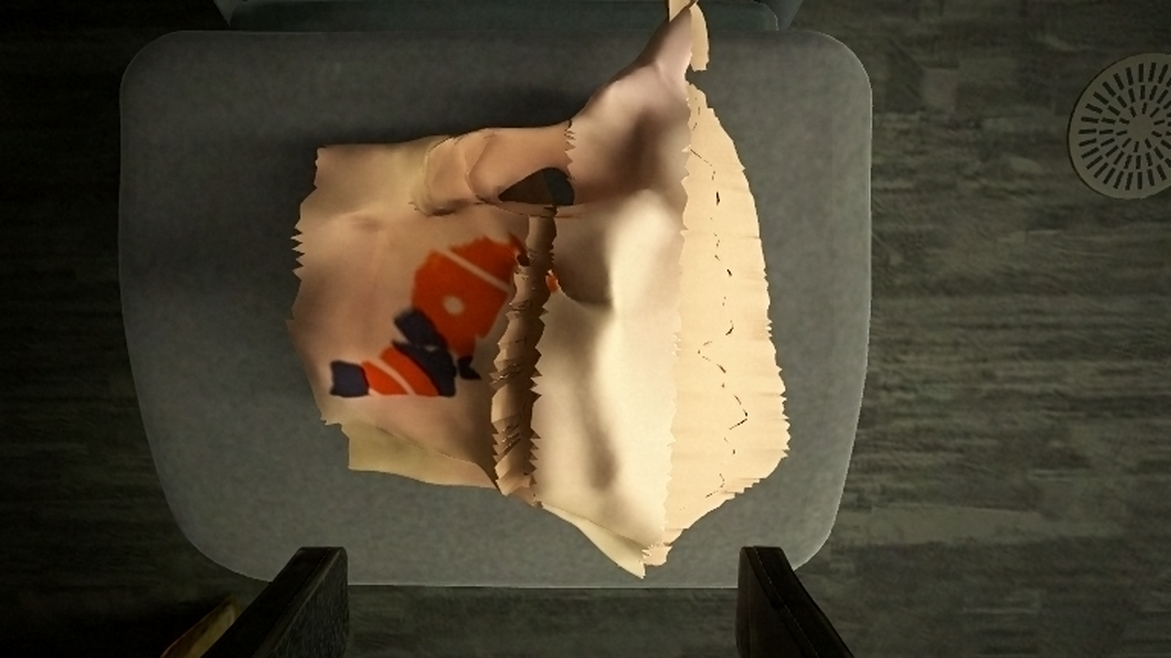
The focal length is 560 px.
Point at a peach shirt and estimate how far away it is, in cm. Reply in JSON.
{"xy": [627, 442], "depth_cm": 19.4}
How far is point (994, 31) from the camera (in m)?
0.86
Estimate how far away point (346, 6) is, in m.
0.39
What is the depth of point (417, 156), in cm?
23.8
